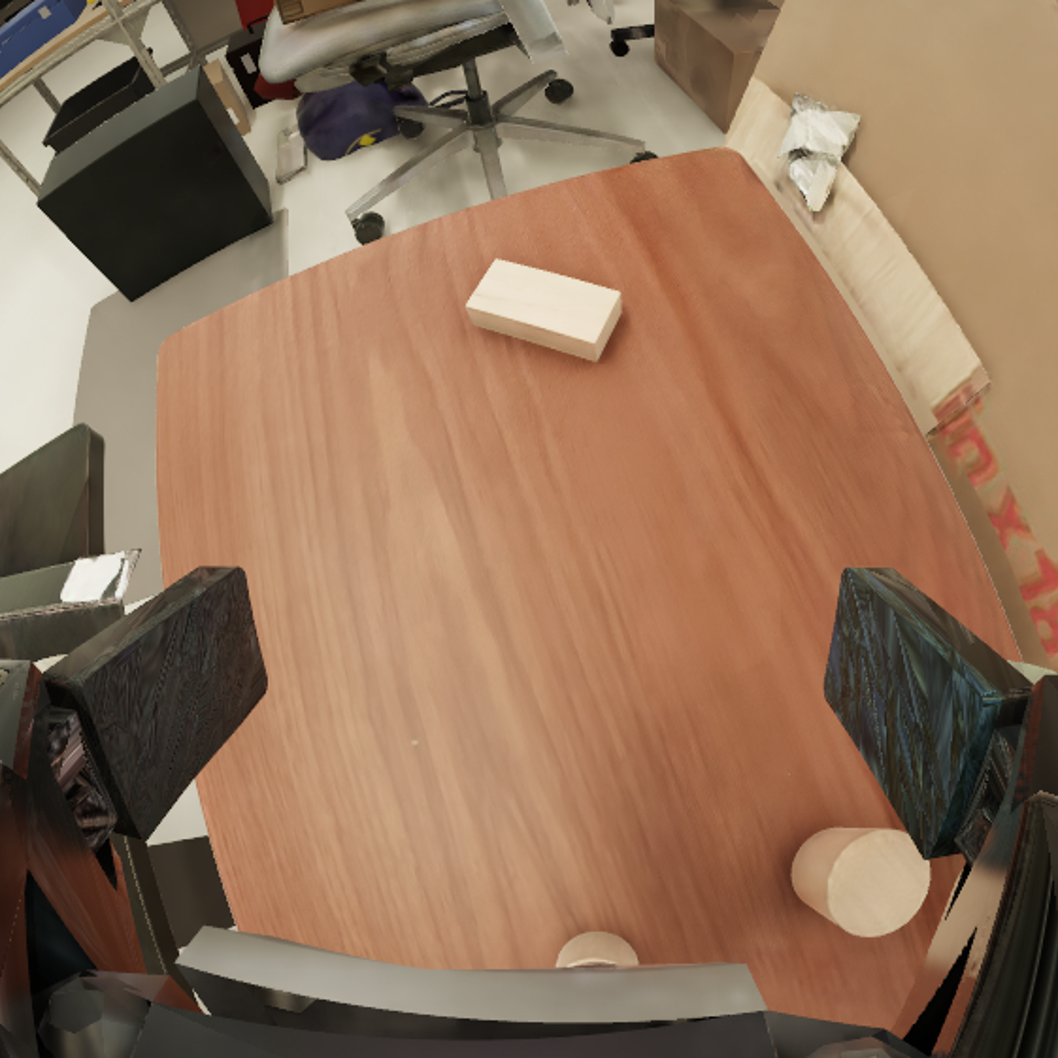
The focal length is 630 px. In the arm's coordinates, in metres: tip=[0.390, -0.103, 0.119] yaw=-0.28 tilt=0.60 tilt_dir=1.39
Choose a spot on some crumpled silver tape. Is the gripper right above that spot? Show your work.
Crumpled silver tape: at (830, 138)
Spot straight below the gripper: (587, 669)
Gap right in the picture ≈ 0.124 m
Gap up in the picture ≈ 0.246 m
Picture right, in the arm's axes = (cos(yaw), sin(yaw)) = (cos(-0.28), sin(-0.28)) = (0.961, -0.276)
Picture up, in the arm's axes = (-sin(yaw), cos(yaw)) = (0.276, 0.961)
Move = gap right · picture right + gap up · picture up = 0.124 · (0.961, -0.276) + 0.246 · (0.276, 0.961) = (0.187, 0.202) m
Goal = tip + move = (0.390, -0.103) + (0.187, 0.202) = (0.577, 0.099) m
Distance to move = √(0.187² + 0.202²) = 0.275 m
Lined up (within 0.02 m)? 0.275 ≥ 0.02, so no
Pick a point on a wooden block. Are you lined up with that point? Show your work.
Wooden block: at (527, 298)
Spot straight below the gripper: (587, 669)
Gap right in the picture ≈ -0.023 m
Gap up in the picture ≈ 0.150 m
Picture right, in the arm's axes = (cos(yaw), sin(yaw)) = (cos(-0.28), sin(-0.28)) = (0.961, -0.276)
Picture up, in the arm's axes = (-sin(yaw), cos(yaw)) = (0.276, 0.961)
Move = gap right · picture right + gap up · picture up = -0.023 · (0.961, -0.276) + 0.150 · (0.276, 0.961) = (0.019, 0.150) m
Goal = tip + move = (0.390, -0.103) + (0.019, 0.150) = (0.409, 0.047) m
Distance to move = √(0.019² + 0.150²) = 0.151 m
Lined up (within 0.02 m)? 0.151 ≥ 0.02, so no
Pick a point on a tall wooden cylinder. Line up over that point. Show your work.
Tall wooden cylinder: at (889, 874)
Spot straight below the gripper: (587, 669)
Gap right in the picture ≈ 0.084 m
Gap up in the picture ≈ -0.064 m
Picture right, in the arm's axes = (cos(yaw), sin(yaw)) = (cos(-0.28), sin(-0.28)) = (0.961, -0.276)
Picture up, in the arm's axes = (-sin(yaw), cos(yaw)) = (0.276, 0.961)
Move = gap right · picture right + gap up · picture up = 0.084 · (0.961, -0.276) + (-0.064) · (0.276, 0.961) = (0.063, -0.085) m
Goal = tip + move = (0.390, -0.103) + (0.063, -0.085) = (0.453, -0.188) m
Distance to move = √(0.063² + (-0.085)²) = 0.106 m
Lined up already (within 0.02 m)? 0.106 ≥ 0.02, so no
